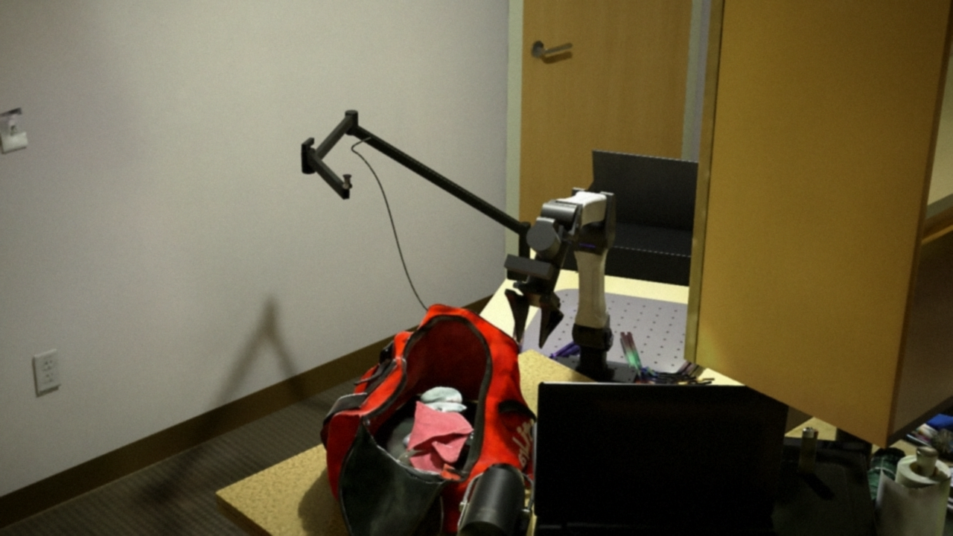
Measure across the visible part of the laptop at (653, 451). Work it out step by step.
Real span ≈ 35.7 cm
Opposite edges: (532, 449), (781, 454)
Span in the image = √((781 − 532)² + (454 − 449)²) = 249 px
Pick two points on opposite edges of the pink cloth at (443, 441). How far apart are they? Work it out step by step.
Real span ≈ 10.3 cm
Opposite edges: (411, 433), (462, 447)
Span in the image = √((462 − 411)² + (447 − 433)²) = 53 px
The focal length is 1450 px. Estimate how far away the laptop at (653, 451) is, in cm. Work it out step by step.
Depth = focal length × real span ÷ span in the image = 1450 × 35.7 ÷ 249 = 207.9 cm
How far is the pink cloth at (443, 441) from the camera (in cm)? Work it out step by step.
Depth = focal length × real span ÷ span in the image = 1450 × 10.3 ÷ 53 = 281.8 cm
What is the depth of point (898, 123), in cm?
164.5
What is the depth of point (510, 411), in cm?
285.8
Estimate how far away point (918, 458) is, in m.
2.288
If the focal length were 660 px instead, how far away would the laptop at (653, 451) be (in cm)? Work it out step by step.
Depth = focal length × real span ÷ span in the image = 660 × 35.7 ÷ 249 = 94.6 cm
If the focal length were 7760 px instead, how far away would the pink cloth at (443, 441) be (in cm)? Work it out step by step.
Depth = focal length × real span ÷ span in the image = 7760 × 10.3 ÷ 53 = 1508.1 cm
